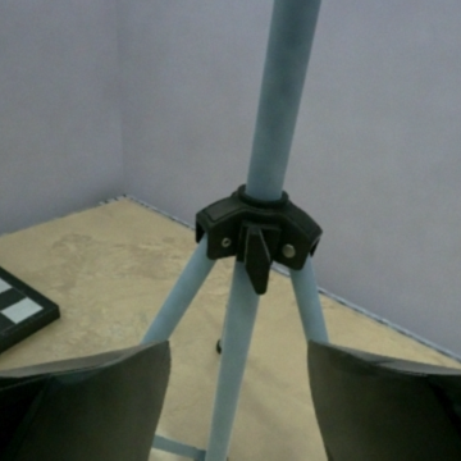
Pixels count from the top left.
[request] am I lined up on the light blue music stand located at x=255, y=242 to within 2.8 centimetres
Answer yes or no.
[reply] Yes.
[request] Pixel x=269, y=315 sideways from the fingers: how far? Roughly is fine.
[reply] Right by 4 centimetres.
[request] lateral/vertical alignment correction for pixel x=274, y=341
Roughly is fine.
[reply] Right by 5 centimetres; down by 29 centimetres.
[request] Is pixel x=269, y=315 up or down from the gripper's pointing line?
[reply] Down.
